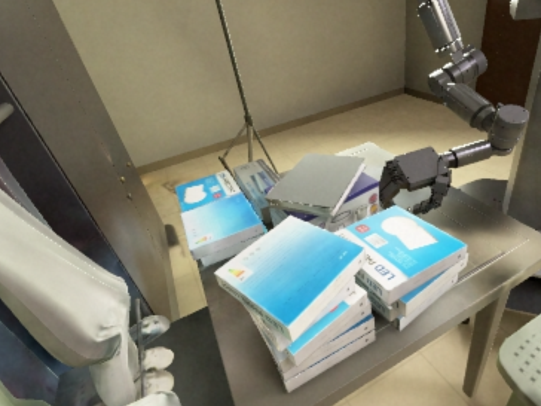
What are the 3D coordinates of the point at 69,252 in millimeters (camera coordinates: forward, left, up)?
(663, 348, -87)

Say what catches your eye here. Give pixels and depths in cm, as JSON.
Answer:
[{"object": "hanging garment", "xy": [43, 295], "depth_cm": 53.6}, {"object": "grey slab", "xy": [321, 176], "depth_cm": 70.0}, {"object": "blue panel light box", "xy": [217, 228], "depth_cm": 83.0}]

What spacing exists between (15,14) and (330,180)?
1.01 metres

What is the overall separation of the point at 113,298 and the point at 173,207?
6.247 ft

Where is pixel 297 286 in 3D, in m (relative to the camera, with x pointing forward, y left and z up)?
(0.452, -0.049, -0.115)

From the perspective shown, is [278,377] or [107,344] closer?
[278,377]

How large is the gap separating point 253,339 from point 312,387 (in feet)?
0.48

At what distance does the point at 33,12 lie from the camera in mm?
1198

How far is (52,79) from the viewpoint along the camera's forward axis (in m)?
1.11

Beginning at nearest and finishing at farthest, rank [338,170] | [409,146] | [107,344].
[107,344]
[338,170]
[409,146]

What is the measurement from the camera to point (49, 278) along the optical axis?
0.57 meters

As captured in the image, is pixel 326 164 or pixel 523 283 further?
pixel 523 283

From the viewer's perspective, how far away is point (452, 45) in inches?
30.88

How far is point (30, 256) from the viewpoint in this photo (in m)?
0.56

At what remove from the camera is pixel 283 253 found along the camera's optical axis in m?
0.51

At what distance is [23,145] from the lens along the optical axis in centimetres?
83.5

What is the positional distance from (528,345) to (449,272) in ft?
1.22

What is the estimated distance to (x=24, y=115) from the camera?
0.81 m
